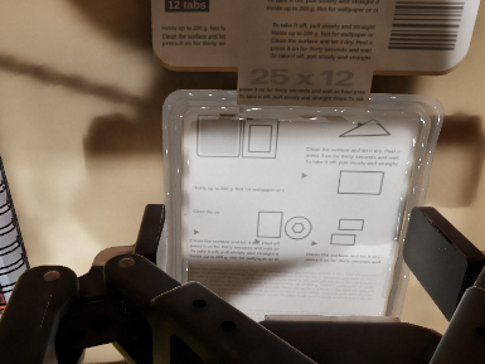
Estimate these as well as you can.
Relative to my gripper, is pixel 121,124 on the left or the right?
Left.

how far sideways is pixel 23,243 from the tool tip
109 mm to the left.

I need the offset from my fingertips to pixel 40,108 along my own left/right, up/down and forward/back axes.
94 mm to the left, 37 mm up, 15 mm forward.

